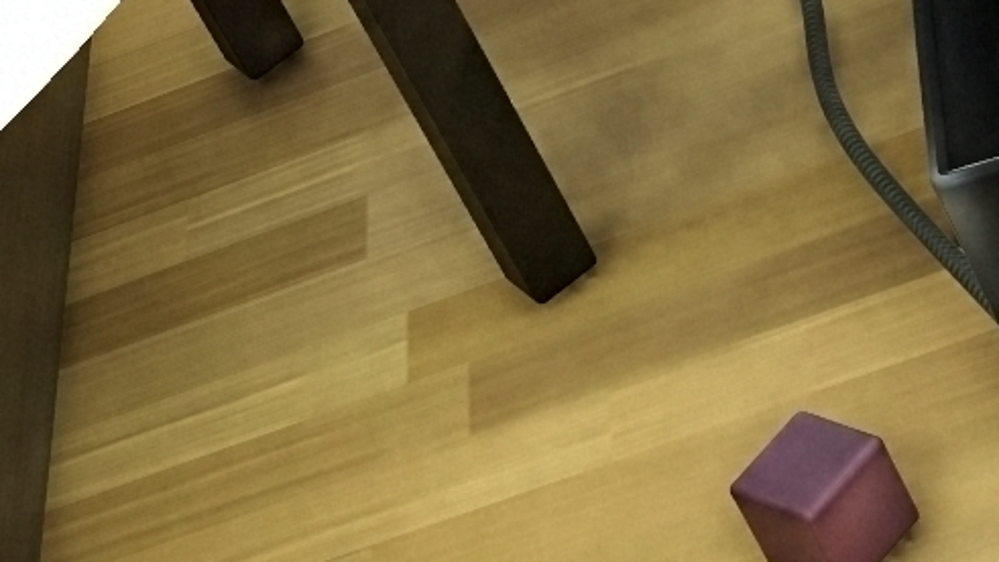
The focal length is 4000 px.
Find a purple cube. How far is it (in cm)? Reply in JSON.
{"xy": [812, 532], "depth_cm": 83.4}
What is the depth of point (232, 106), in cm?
108.7
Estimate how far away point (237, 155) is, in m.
1.069
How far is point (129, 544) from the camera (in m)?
0.963
